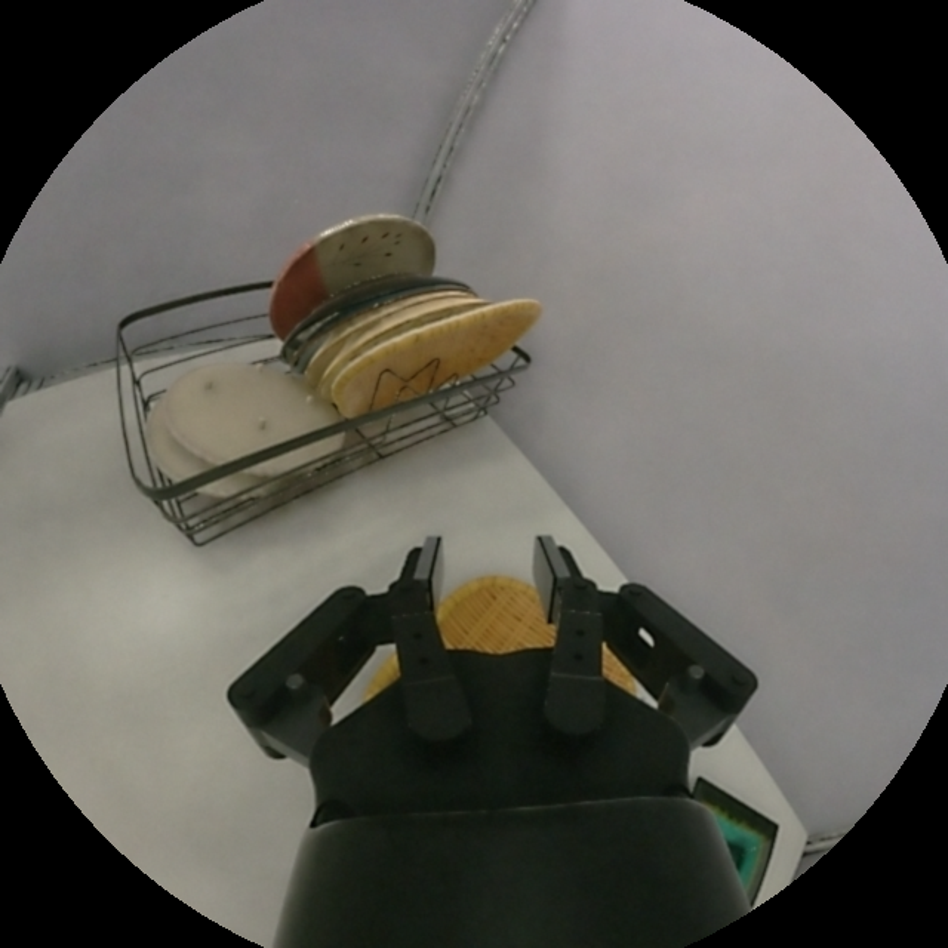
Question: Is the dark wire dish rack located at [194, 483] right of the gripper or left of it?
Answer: Left, that's it.

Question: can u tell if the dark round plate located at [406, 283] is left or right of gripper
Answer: Confirmed: left.

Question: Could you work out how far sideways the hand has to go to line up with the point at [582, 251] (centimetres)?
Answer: Around 11.9 cm right.

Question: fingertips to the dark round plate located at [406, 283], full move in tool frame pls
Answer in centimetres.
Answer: It's 6.3 cm left, 15.6 cm up and 16.4 cm forward in the gripper's frame.

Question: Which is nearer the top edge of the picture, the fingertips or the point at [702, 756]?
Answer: The fingertips are closer to the top edge than the point at [702, 756].

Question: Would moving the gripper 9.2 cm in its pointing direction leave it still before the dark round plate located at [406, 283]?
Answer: Yep.

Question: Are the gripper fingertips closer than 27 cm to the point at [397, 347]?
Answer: Yep.

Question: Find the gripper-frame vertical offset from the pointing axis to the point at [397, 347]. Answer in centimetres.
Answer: For the arm to point straight at the point at [397, 347], its up/down shift in gripper coordinates is 9.7 cm up.

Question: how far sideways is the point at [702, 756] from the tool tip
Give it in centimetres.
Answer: About 23.9 cm right, I think.

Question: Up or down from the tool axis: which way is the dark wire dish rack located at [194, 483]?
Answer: It's up.

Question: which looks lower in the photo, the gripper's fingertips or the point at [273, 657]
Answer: The point at [273, 657] is lower in the photo.

